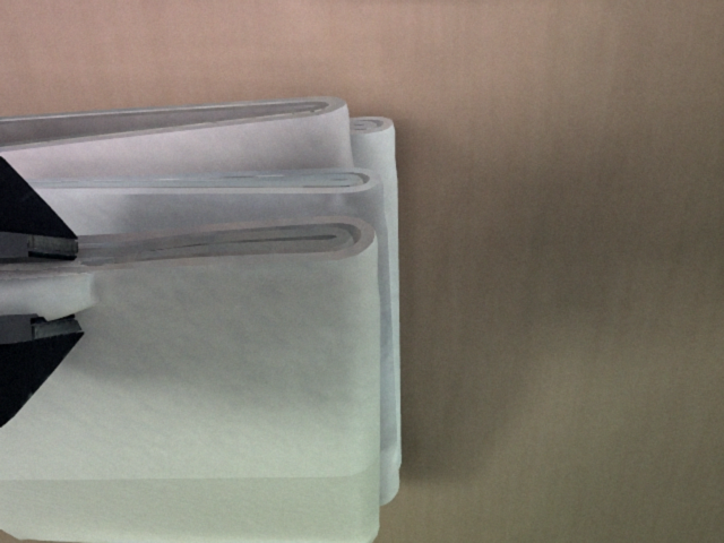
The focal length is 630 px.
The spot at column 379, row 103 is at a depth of twenty-four centimetres.
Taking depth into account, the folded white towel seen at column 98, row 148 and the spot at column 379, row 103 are ten centimetres apart.
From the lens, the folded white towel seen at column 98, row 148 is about twenty centimetres away.
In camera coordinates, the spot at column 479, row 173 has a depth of twenty-six centimetres.
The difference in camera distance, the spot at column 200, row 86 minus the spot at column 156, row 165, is five centimetres.
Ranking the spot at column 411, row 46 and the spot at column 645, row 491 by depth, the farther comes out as the spot at column 645, row 491.
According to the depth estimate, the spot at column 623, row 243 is twenty-seven centimetres from the camera.
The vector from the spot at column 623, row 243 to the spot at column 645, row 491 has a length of fifteen centimetres.
